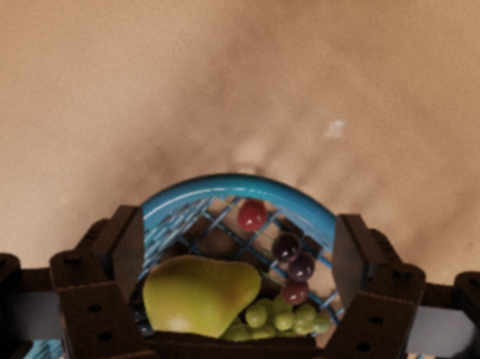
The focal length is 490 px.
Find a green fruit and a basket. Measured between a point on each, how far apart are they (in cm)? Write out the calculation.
Green fruit: at (175, 284), depth ≈ 31.9 cm
Basket: at (189, 200), depth ≈ 18.6 cm
Gap across the image ≈ 8.5 cm
Depth gap = 31.9 − 18.6 = 13.3 cm
Straight-line distance = √(gap across the image² + depth gap²) = √(8.5² + 13.3²) = 15.8 cm
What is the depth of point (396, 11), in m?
0.340
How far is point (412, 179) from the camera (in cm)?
36.5
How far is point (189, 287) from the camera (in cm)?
31.8
